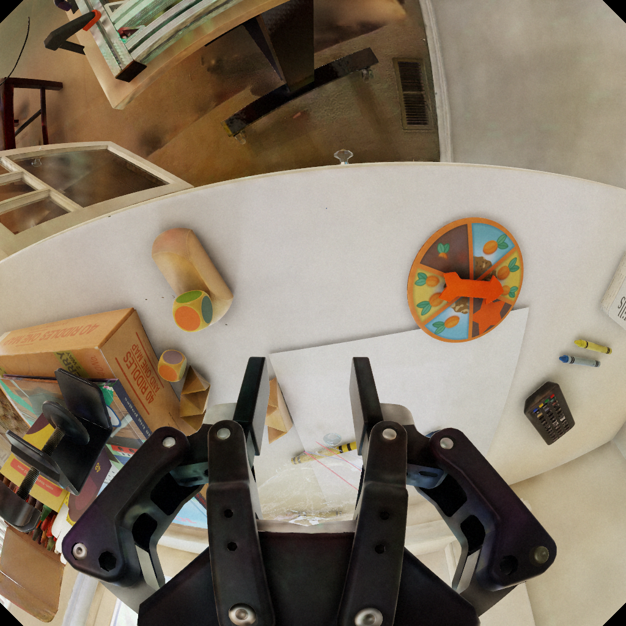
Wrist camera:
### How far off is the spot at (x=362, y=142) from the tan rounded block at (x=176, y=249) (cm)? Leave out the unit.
114.5

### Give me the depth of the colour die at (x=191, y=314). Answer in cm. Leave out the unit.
15.7

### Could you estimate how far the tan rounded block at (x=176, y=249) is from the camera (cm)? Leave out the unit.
16.1

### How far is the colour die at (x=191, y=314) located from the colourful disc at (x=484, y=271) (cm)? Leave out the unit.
19.5

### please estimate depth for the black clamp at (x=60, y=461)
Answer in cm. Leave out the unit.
14.1

